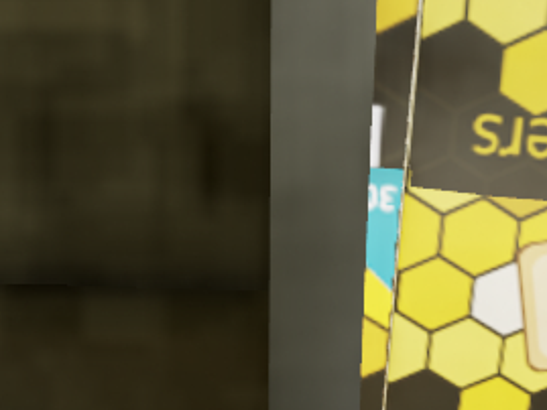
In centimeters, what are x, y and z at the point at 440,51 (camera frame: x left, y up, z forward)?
(-3.9, 3.6, 25.4)

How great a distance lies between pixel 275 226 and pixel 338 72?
0.046 feet

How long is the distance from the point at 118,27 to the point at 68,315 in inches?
2.14

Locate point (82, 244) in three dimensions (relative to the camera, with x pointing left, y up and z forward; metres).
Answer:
(0.037, -0.008, 0.218)

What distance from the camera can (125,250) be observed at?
0.22m

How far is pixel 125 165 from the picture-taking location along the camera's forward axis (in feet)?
0.69

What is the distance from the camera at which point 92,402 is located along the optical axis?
0.593ft

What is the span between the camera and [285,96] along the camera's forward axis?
3.41 inches

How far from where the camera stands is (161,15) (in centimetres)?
20.1

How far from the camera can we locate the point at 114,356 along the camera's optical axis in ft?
0.64

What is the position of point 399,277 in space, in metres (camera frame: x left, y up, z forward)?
(-0.032, -0.018, 0.277)

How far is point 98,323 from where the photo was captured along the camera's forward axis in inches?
8.13

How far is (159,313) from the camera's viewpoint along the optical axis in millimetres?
210

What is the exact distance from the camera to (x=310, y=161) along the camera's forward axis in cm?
8.8
